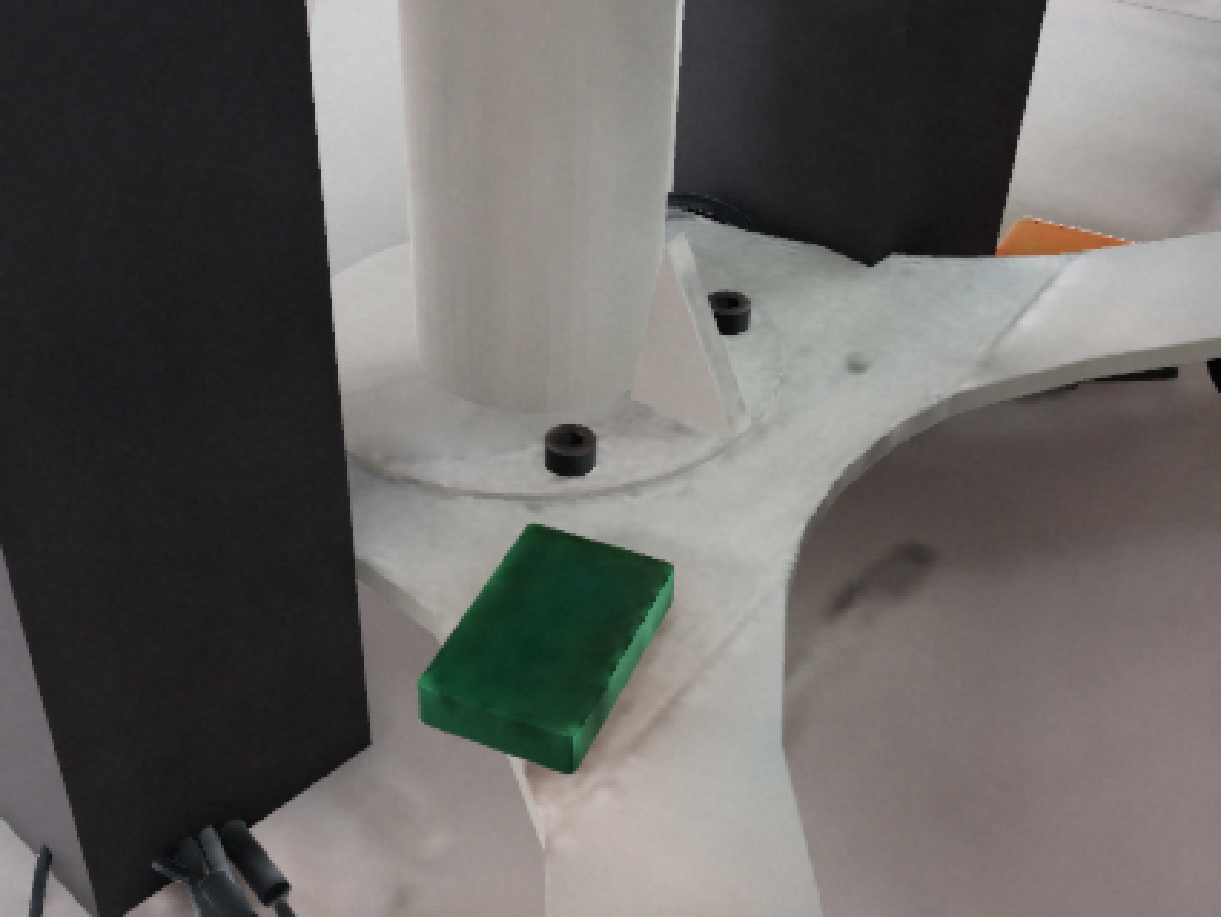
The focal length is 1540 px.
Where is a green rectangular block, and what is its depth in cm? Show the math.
Location: (611, 600)
Edge pixels: (472, 600), (624, 687)
Apparent size = √((624 − 472)² + (687 − 600)²) = 175 px
Real size ≈ 6.6 cm
Distance from the camera = focal length × real size / apparent size = 1540 × 6.6 / 175 = 58.1 cm
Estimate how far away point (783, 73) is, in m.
0.816
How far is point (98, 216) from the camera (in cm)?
46.7
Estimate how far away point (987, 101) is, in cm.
84.2
